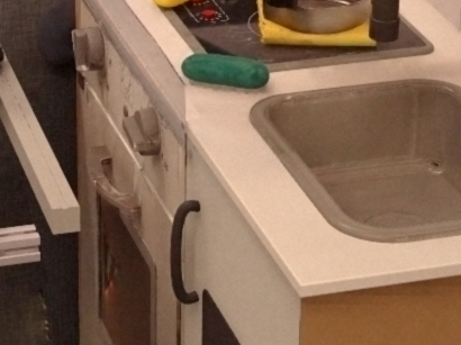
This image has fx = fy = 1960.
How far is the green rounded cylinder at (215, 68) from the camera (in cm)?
160.8
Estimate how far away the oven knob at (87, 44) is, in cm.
182.0
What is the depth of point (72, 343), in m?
2.136
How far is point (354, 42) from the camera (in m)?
1.627
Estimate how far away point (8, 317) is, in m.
2.101
